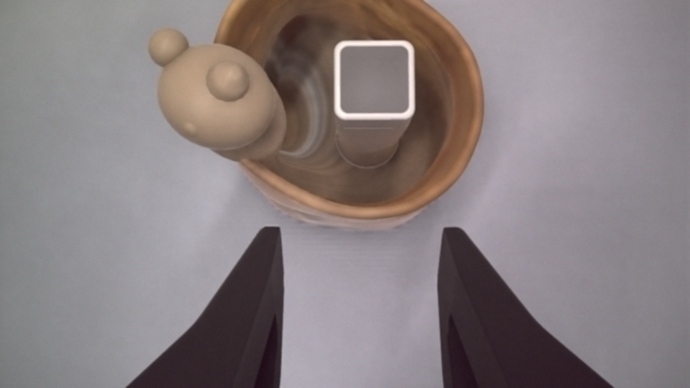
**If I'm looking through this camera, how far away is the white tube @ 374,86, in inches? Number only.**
8.0

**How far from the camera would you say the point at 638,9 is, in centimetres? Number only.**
28.5

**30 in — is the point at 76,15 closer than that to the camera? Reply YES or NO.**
YES

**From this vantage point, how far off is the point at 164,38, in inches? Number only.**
7.4

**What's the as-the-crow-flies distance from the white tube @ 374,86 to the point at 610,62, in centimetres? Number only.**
12.2

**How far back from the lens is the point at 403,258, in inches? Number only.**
11.0

